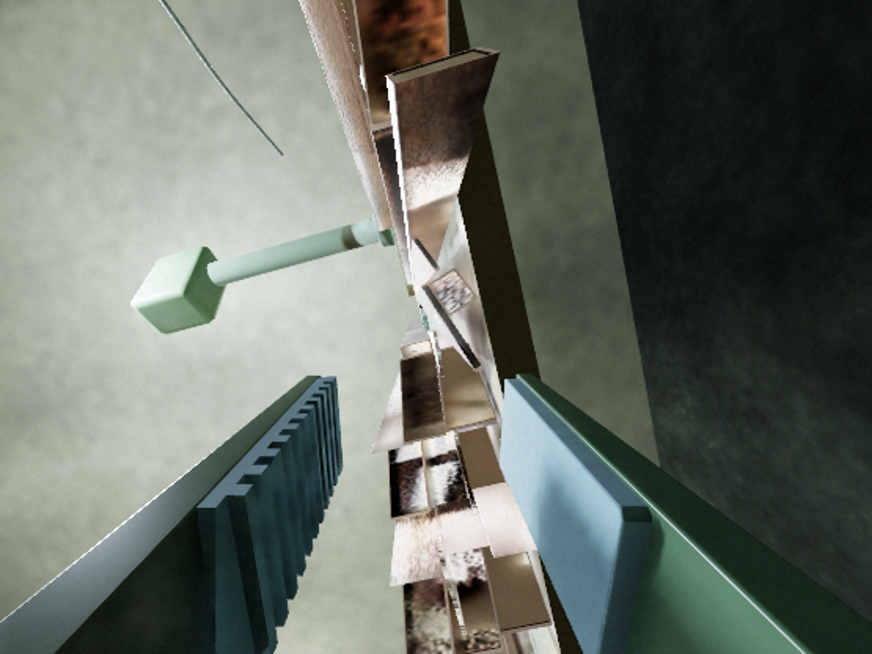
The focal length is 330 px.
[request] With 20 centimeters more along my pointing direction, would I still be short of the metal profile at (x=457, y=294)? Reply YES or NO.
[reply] NO.
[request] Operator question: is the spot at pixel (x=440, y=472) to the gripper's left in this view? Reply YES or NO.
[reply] NO.
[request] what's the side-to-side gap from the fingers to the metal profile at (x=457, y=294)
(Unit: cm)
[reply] About 2 centimeters right.
